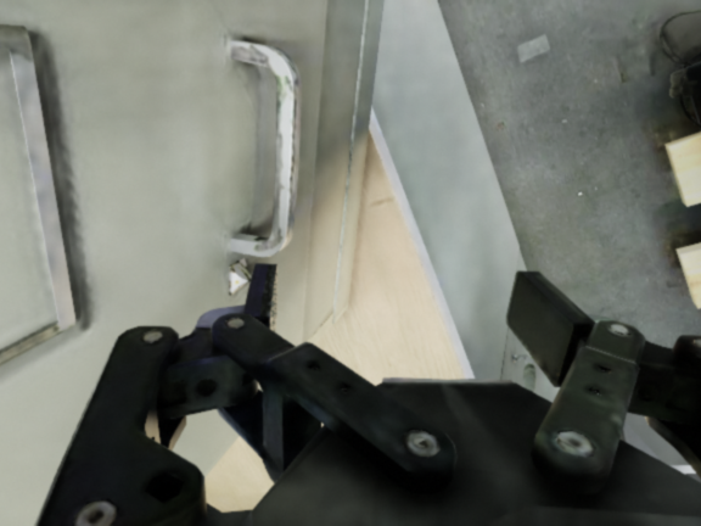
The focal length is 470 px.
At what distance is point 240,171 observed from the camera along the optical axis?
0.217 m

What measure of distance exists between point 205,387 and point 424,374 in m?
0.388

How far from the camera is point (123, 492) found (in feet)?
0.226

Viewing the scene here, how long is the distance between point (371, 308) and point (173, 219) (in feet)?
1.025

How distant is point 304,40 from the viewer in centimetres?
24.6

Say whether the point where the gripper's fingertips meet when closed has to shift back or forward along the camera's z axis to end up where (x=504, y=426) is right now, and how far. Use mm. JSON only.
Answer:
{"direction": "back", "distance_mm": 85}

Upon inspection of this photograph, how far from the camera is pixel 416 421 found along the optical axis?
83 mm

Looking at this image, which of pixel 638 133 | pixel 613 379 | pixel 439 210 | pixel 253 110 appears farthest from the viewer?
pixel 638 133

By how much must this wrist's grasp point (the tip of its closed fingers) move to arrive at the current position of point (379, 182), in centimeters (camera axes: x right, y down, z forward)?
(1.1, -7.8, 24.5)

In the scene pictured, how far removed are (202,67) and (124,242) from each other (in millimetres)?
73

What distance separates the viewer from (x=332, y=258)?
403 mm

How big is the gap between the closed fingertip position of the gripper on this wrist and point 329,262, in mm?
221

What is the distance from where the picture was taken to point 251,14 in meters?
0.197

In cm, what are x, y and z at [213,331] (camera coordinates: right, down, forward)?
(-3.3, 1.7, 11.2)

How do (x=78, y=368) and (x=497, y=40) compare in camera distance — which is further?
(x=497, y=40)

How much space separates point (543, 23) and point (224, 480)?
44.67 inches

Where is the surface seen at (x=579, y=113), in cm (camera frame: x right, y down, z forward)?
(53.3, -34.8, 112.5)

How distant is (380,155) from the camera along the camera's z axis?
416mm

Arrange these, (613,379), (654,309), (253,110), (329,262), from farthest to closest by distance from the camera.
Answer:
(654,309), (329,262), (253,110), (613,379)

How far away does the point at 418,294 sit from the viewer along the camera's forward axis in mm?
449

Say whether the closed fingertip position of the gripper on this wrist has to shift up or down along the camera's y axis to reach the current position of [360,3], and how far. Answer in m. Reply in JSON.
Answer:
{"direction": "up", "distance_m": 0.188}

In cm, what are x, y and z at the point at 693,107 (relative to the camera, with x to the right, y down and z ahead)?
(73.4, -33.4, 105.0)

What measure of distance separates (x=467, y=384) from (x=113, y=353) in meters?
0.078

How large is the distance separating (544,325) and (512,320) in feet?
0.069

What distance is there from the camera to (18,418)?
0.135m

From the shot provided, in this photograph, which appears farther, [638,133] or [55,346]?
[638,133]

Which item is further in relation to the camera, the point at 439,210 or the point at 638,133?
the point at 638,133
